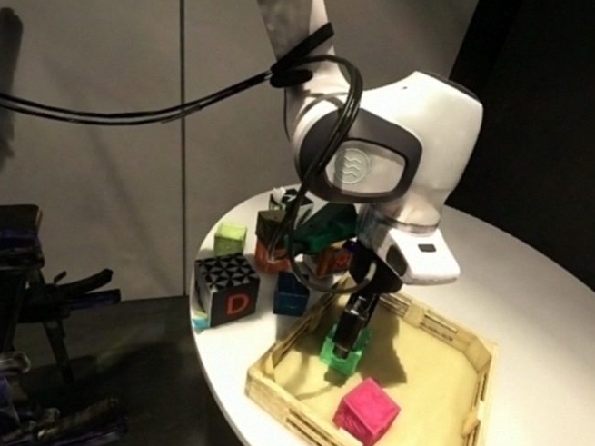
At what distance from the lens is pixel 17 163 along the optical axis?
1073mm

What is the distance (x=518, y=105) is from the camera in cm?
117.3

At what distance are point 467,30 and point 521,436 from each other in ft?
4.352

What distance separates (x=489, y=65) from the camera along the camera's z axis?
4.282 feet

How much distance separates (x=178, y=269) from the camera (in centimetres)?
144.0

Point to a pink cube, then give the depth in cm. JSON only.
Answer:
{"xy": [377, 414], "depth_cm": 37.3}

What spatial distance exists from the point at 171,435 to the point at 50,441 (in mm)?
812

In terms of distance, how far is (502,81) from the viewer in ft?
4.075

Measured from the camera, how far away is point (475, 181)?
4.425 ft

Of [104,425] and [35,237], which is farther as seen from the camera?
[35,237]

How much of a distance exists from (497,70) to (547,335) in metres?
1.102

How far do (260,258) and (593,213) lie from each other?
1007 millimetres

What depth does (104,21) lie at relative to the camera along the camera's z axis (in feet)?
3.093

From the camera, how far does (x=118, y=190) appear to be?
119.4cm

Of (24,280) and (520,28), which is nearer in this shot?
(24,280)

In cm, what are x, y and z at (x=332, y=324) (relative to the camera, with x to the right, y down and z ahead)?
(6.5, 17.7, 55.0)

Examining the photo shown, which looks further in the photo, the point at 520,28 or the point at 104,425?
the point at 520,28

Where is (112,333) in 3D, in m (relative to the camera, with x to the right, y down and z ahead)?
(-0.714, 0.438, 1.320)
